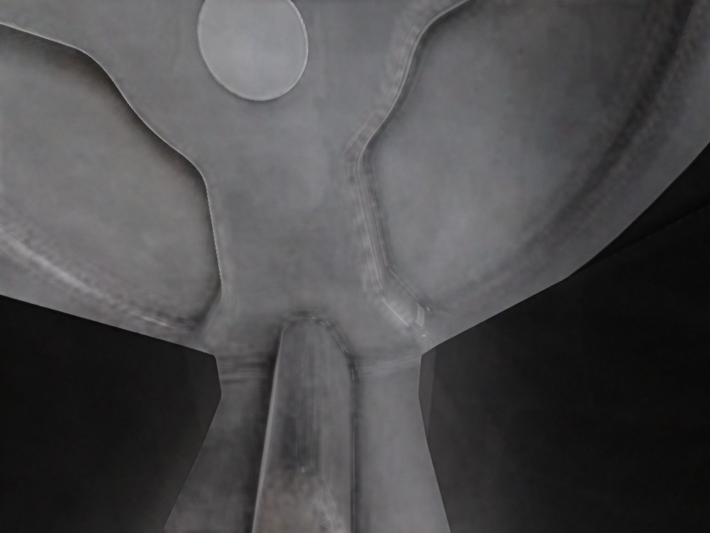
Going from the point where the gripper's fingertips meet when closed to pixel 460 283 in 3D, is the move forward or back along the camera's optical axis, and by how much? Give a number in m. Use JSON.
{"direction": "forward", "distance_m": 0.055}

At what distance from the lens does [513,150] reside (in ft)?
0.42

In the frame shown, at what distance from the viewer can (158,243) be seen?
0.14m

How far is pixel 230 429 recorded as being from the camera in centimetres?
13.8

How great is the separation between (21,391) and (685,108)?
5.56 inches

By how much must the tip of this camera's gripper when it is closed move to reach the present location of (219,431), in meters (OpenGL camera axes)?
(-0.034, -0.027, -0.037)

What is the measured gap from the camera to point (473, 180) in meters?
0.13

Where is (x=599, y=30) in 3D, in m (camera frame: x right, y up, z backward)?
(0.061, 0.059, -0.110)

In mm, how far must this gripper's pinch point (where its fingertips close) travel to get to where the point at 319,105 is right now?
63

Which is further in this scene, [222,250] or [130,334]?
[222,250]

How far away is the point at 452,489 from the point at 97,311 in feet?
0.43

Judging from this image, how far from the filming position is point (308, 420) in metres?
0.12

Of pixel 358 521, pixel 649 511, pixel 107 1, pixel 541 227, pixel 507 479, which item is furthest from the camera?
pixel 541 227

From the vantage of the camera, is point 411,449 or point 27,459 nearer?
point 27,459

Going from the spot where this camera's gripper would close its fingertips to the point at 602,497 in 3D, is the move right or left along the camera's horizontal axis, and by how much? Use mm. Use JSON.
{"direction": "right", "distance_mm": 25}

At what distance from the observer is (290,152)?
0.11 meters

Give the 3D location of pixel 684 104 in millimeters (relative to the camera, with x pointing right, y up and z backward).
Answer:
(82, 40, -109)

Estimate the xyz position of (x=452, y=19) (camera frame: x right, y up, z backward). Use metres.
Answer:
(0.024, 0.061, -0.109)

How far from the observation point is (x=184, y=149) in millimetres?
113

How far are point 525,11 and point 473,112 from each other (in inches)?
1.01

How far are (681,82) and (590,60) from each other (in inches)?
0.88

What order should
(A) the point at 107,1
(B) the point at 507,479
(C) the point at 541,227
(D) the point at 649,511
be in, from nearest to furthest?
(D) the point at 649,511
(B) the point at 507,479
(A) the point at 107,1
(C) the point at 541,227

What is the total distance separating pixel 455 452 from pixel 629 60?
10.9cm

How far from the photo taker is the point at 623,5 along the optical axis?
10.7 centimetres

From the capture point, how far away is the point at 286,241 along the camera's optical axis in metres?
0.13

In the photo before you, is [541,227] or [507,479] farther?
[541,227]
